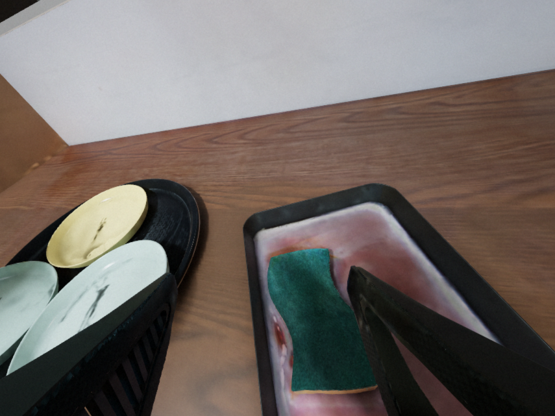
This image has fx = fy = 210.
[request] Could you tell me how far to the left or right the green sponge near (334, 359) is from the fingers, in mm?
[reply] 61 mm right.
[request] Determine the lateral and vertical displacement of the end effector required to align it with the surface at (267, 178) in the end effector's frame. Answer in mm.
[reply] 25 mm right, 56 mm down.
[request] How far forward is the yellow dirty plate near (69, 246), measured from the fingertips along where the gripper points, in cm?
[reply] 24.1 cm.
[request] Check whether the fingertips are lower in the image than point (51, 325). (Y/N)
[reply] N.
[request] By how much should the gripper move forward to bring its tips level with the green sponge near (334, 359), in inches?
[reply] 1.2 in.
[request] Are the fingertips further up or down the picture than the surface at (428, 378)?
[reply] Up.
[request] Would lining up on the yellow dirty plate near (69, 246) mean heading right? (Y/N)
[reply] N.
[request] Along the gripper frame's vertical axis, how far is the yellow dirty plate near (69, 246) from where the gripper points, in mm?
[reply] 170 mm down.
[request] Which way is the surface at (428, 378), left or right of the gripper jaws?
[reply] Right.
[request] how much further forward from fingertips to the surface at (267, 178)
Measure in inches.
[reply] 11.9 in.
